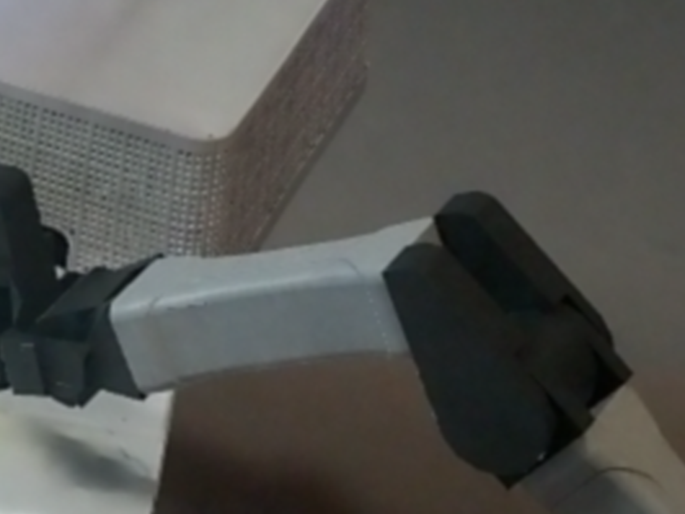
Depth to the spot at (177, 306), please. Give it in centimeters. Don't use digits.
Answer:
Two hundred forty-three centimetres.
What's the spatial distance between the spot at (451, 362) and the spot at (177, 306) (centimeters)? Don't use digits.
Answer:
Seventeen centimetres.
What's the camera's distance to the spot at (670, 40) (centimeters)? Don't use digits.
Answer:
Four hundred fifty-eight centimetres.
What's the depth to the spot at (451, 362) (centimeters)? Don't use digits.
Answer:
Two hundred thirty-five centimetres.
